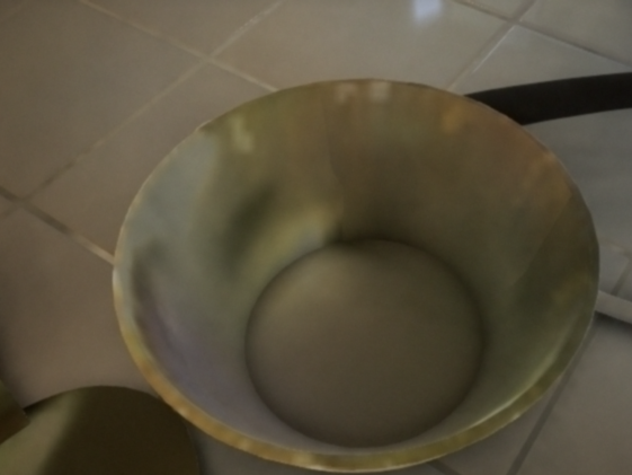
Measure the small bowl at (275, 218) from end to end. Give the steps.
True size ≈ 13.5 cm
Edge pixels: (112, 275), (600, 275)
Size in the image = 600 - 112 = 488 px
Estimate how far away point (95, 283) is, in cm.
25.9
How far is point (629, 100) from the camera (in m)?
0.265
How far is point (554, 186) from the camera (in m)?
0.213
